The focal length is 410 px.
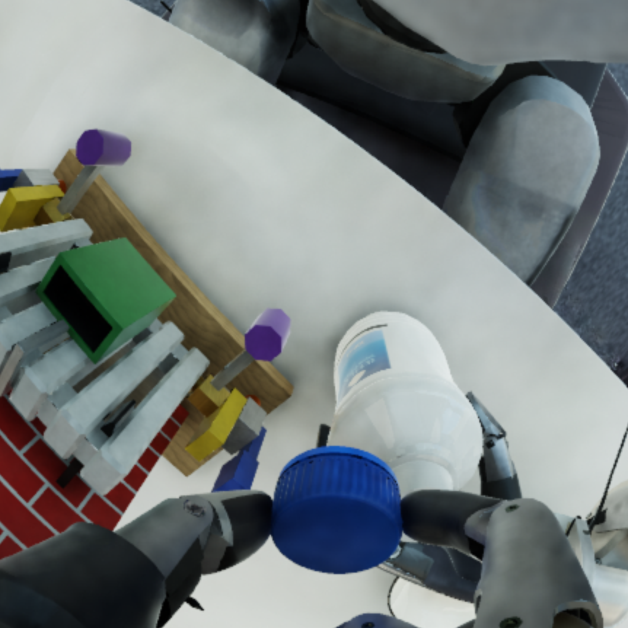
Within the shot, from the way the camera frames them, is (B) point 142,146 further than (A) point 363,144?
No

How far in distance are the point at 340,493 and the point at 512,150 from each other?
24.9 centimetres

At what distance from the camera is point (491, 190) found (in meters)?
0.254

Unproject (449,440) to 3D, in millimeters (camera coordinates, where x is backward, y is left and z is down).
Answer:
(-137, -48, 46)

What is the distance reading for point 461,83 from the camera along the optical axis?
21.1 cm

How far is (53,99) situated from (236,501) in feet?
0.975

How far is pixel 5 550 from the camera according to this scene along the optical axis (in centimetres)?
11.0

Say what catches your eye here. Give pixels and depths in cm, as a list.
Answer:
- green rectangular container [118,292]: 16.1 cm
- light grey slatted rack [80,437]: 13.1 cm

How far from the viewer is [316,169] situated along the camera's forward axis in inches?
8.92

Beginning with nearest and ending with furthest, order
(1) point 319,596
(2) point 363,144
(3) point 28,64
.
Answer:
1. (3) point 28,64
2. (1) point 319,596
3. (2) point 363,144

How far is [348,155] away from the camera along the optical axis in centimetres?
22.2

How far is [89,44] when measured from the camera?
21.1 cm

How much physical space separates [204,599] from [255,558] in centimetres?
11.6

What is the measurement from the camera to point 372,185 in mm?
226

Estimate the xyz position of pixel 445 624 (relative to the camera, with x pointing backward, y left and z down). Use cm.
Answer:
(-31.3, -12.4, 31.5)

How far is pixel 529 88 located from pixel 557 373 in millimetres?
203

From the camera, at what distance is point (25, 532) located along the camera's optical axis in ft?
0.404

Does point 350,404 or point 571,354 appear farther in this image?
point 571,354
